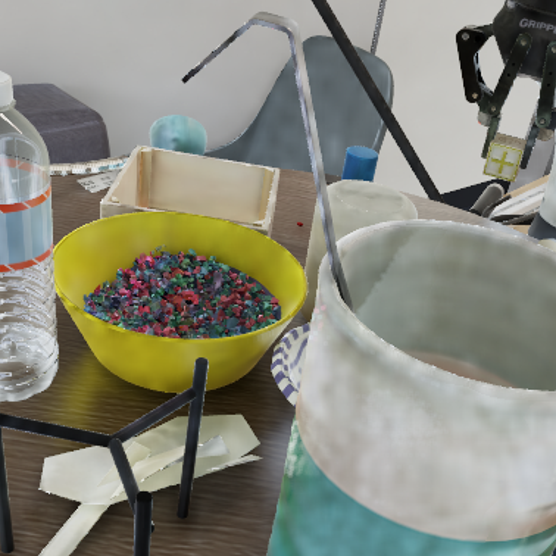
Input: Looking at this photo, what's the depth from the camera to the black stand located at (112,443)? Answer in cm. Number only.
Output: 35.1
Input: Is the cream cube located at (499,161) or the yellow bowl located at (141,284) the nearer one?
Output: yellow bowl
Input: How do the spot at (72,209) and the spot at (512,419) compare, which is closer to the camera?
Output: spot at (512,419)
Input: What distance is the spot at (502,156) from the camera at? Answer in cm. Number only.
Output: 70.0
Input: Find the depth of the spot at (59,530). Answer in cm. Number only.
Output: 42.1
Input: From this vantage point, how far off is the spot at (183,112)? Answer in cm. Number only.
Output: 227.1
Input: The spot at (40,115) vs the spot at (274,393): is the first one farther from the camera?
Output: yes
